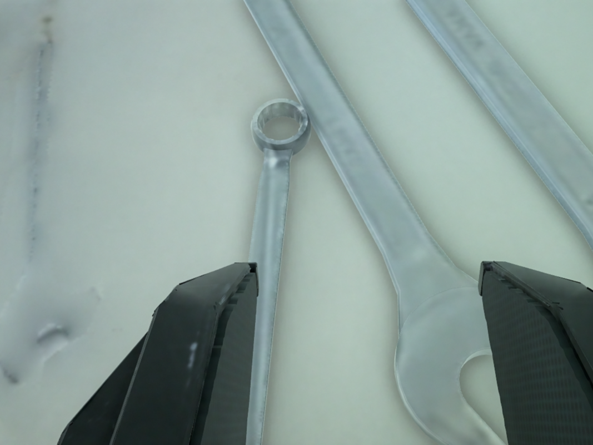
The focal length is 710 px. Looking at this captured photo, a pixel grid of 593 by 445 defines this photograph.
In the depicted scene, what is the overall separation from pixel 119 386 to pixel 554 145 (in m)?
0.16

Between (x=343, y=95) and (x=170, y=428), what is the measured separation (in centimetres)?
16.4

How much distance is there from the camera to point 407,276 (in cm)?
18.8

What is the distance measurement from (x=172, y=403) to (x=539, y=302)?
4.5cm

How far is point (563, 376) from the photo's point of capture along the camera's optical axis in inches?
2.91

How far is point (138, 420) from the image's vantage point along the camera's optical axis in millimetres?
65

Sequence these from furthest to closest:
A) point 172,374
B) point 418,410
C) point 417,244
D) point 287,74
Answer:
point 287,74
point 417,244
point 418,410
point 172,374

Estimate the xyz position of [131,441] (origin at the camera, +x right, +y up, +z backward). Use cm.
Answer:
(-1.5, -2.0, -6.3)

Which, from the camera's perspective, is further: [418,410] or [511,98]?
[511,98]

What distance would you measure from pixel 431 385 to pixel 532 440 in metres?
0.09

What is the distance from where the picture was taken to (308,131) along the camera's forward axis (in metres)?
0.21

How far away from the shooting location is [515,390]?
9.2cm

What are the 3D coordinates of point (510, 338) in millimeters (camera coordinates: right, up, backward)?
(28, -15, -94)

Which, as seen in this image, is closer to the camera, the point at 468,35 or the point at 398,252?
the point at 398,252

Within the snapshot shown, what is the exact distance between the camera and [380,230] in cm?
19.5

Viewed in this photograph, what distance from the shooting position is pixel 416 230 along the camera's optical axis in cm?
19.4

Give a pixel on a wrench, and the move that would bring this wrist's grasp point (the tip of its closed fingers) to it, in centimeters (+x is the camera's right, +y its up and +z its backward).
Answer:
(448, 326), offset (2.7, -1.8, -6.9)

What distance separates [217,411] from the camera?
7.3 centimetres
